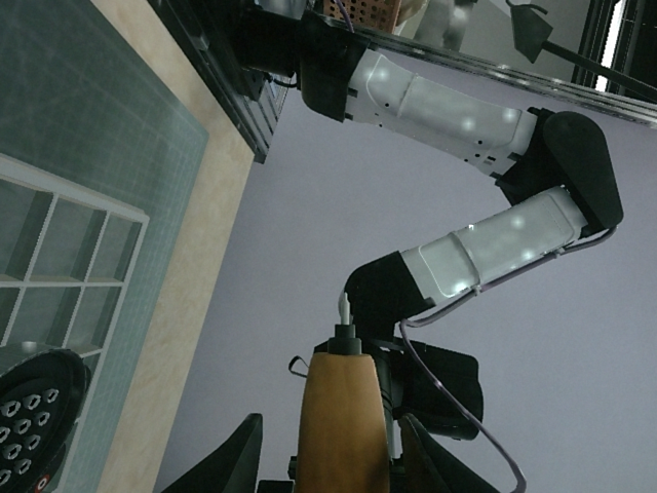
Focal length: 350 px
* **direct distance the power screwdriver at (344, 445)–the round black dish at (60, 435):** 247 millimeters.
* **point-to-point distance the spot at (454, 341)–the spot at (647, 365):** 376 millimeters.
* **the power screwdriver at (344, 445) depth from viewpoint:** 146 millimeters.
